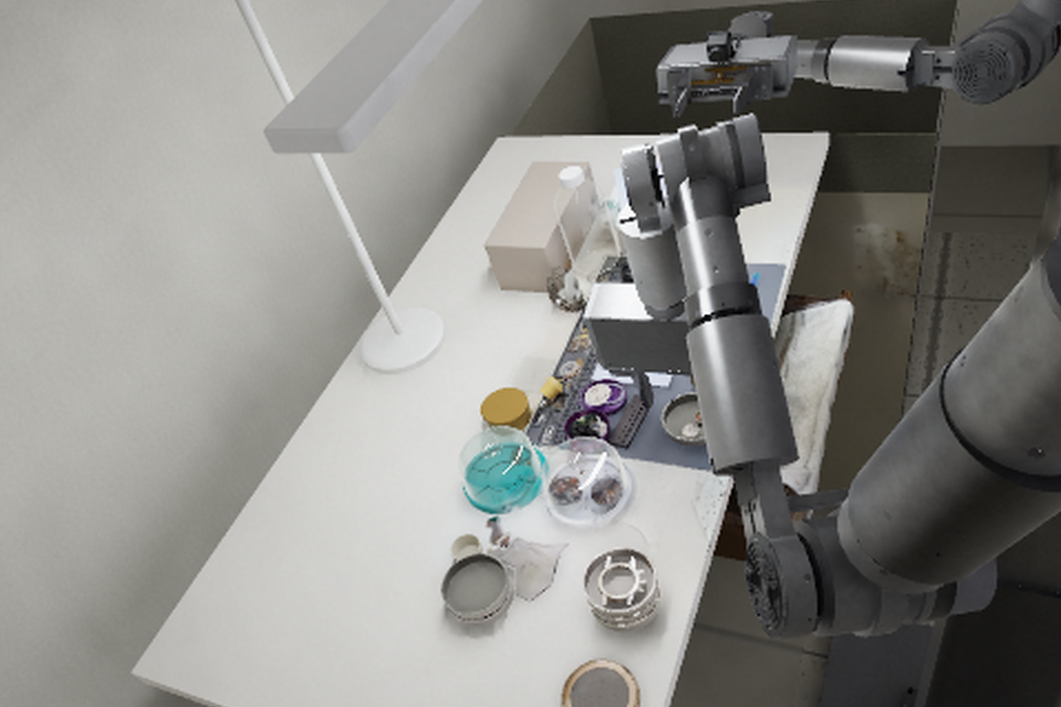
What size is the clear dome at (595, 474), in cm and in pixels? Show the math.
Physical span ≈ 8.6 cm
Endpoints: (545, 492), (624, 465)
Span in the image = √((624 - 545)² + (492 - 465)²) = 83 px
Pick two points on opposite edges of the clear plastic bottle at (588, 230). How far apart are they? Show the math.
Physical span ≈ 12.0 cm
Endpoints: (574, 188), (602, 272)
Span in the image = √((602 - 574)² + (272 - 188)²) = 89 px
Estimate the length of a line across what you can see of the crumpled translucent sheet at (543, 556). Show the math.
Physical span ≈ 5.9 cm
Endpoints: (516, 574), (565, 543)
Span in the image = √((565 - 516)² + (574 - 543)²) = 58 px
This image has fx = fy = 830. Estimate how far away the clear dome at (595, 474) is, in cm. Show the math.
Distance from the camera = focal length · physical span / span in the image = 830 · 8.6 / 83 = 86.0 cm
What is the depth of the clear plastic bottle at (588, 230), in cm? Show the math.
Distance from the camera = focal length · physical span / span in the image = 830 · 12.0 / 89 = 111.9 cm
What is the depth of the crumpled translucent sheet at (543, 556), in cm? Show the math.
Distance from the camera = focal length · physical span / span in the image = 830 · 5.9 / 58 = 84.4 cm
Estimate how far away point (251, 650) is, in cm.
86.4
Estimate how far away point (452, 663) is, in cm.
79.8
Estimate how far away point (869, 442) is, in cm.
172.3
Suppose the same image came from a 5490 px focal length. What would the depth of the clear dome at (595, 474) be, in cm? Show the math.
Distance from the camera = focal length · physical span / span in the image = 5490 · 8.6 / 83 = 568.8 cm
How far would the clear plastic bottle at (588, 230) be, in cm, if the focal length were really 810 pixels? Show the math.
Distance from the camera = focal length · physical span / span in the image = 810 · 12.0 / 89 = 109.2 cm
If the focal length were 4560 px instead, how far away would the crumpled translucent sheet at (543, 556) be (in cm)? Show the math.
Distance from the camera = focal length · physical span / span in the image = 4560 · 5.9 / 58 = 463.9 cm
